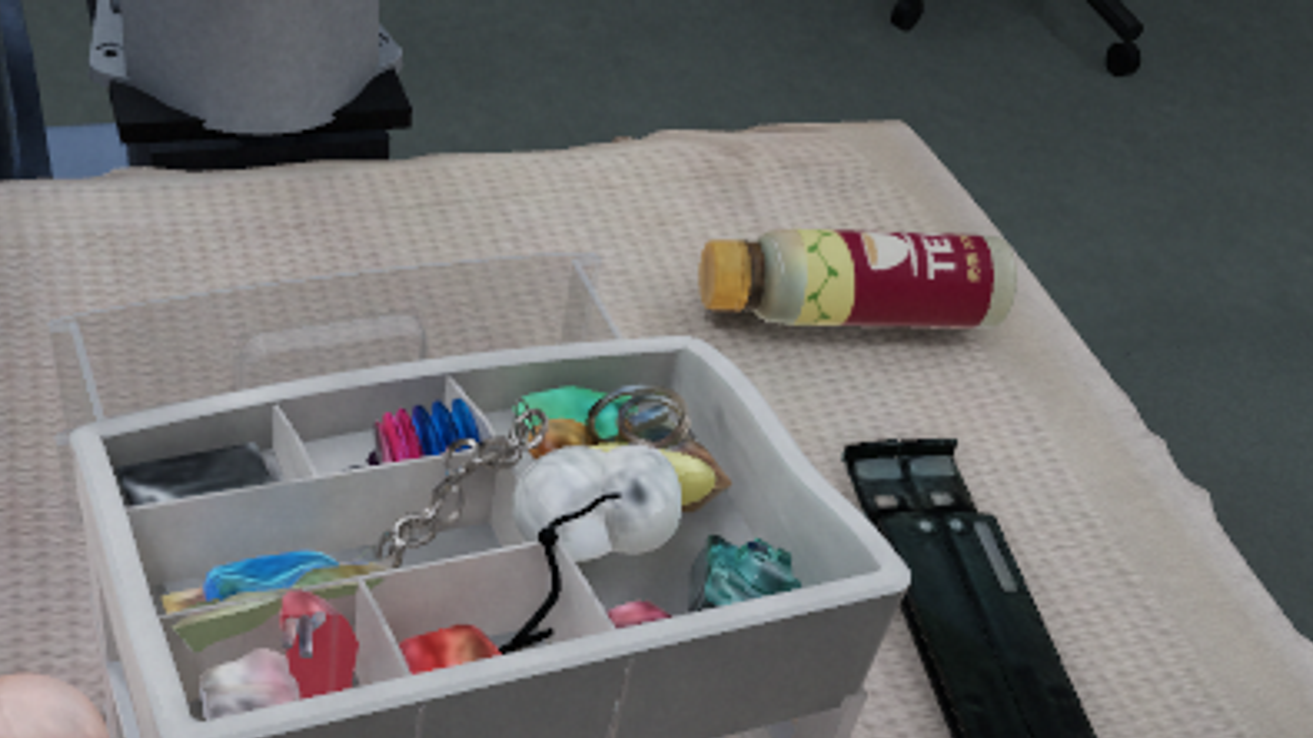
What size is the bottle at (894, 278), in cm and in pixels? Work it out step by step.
True span ≈ 15.3 cm
Edges: (751, 275), (1017, 282)
Span in the image = √((1017 - 751)² + (282 - 275)²) = 266 px
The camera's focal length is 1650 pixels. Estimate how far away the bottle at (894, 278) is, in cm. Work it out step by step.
Distance from the camera = focal length × true span / span in the image = 1650 × 15.3 / 266 = 94.9 cm
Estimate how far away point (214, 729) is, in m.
0.40
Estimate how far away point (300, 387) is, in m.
0.53
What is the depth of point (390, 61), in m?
1.02
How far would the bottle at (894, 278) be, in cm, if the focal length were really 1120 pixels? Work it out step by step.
Distance from the camera = focal length × true span / span in the image = 1120 × 15.3 / 266 = 64.4 cm
